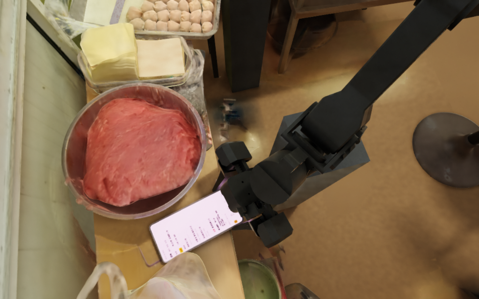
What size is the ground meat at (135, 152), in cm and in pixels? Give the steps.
Real size ≈ 20.8 cm
Opposite edges: (87, 148), (199, 159)
Size in pixels = √((199 − 87)² + (159 − 148)²) = 113 px
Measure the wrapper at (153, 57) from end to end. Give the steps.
Real size ≈ 9.2 cm
Opposite edges: (137, 59), (182, 55)
Size in pixels = √((182 − 137)² + (59 − 55)²) = 45 px
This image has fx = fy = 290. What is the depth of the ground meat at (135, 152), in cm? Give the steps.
Distance from the camera = focal length × real size / size in pixels = 290 × 20.8 / 113 = 53.4 cm
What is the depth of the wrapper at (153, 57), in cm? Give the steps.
Distance from the camera = focal length × real size / size in pixels = 290 × 9.2 / 45 = 59.3 cm
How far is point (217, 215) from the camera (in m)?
0.534
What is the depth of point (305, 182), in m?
0.635
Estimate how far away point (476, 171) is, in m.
1.311
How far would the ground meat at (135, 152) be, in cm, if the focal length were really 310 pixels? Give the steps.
Distance from the camera = focal length × real size / size in pixels = 310 × 20.8 / 113 = 57.1 cm
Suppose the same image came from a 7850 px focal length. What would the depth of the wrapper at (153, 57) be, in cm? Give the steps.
Distance from the camera = focal length × real size / size in pixels = 7850 × 9.2 / 45 = 1604.9 cm
